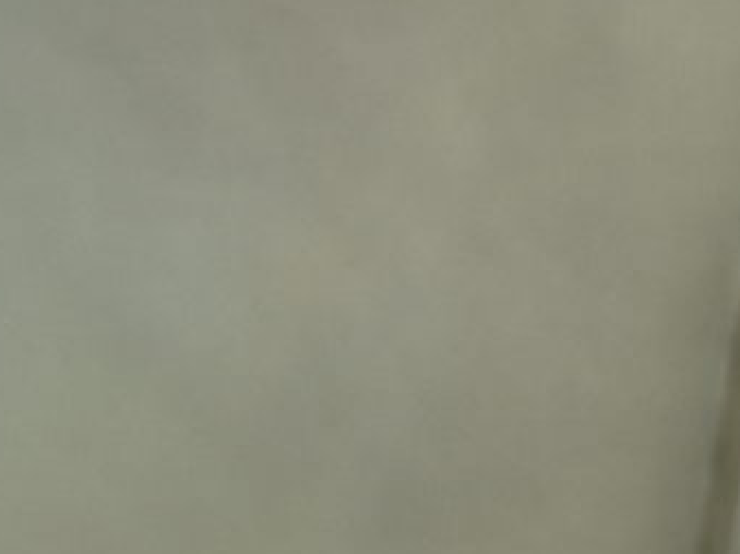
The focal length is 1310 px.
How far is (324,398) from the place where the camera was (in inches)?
2.72

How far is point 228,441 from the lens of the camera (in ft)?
0.230

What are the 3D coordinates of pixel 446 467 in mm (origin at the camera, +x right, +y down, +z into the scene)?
(4, 10, 71)

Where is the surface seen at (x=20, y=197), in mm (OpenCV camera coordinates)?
(-17, -4, 64)

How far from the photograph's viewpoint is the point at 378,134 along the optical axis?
0.063m

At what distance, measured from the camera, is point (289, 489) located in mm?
71

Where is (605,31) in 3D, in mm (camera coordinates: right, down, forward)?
(11, -11, 61)

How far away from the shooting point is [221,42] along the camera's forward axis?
61mm

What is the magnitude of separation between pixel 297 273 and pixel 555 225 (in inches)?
0.51

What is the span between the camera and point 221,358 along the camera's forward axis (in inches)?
2.67

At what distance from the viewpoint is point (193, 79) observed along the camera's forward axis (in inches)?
2.41

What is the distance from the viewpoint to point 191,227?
6.5 centimetres

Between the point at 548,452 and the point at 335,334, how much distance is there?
0.013 meters

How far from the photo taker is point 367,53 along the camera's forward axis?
0.201ft

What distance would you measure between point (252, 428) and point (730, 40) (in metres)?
0.031

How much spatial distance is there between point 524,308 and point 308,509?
0.017 metres
